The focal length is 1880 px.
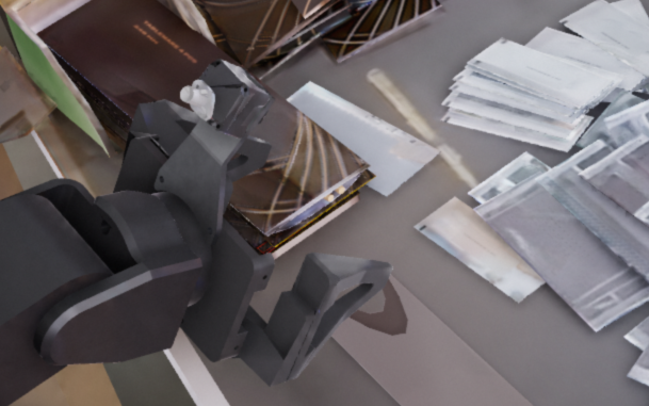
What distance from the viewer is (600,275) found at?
1.06 meters

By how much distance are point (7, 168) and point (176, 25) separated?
32.8 centimetres

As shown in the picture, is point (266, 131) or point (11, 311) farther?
point (266, 131)

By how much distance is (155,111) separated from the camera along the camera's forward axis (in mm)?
937

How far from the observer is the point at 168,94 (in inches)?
47.81

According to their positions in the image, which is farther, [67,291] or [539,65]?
[539,65]

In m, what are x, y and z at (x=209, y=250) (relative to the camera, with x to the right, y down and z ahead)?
(-0.054, 0.023, 0.885)

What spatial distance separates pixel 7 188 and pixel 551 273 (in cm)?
61.9

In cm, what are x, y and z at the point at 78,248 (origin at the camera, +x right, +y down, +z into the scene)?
(-11.0, 2.0, 83.7)

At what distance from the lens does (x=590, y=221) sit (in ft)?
3.55

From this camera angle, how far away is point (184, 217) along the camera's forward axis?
883mm

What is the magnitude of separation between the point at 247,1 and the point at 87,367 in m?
0.53

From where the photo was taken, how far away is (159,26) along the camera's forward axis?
4.159 ft

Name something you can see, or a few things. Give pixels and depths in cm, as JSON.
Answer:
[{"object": "white sachet", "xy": [636, 37], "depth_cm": 118.8}, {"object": "translucent grey packet", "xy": [574, 250], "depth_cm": 107.4}]

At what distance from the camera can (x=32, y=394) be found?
5.587ft

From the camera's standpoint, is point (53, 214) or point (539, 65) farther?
point (539, 65)

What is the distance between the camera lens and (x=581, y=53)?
1.19 meters

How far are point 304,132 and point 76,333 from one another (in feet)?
1.18
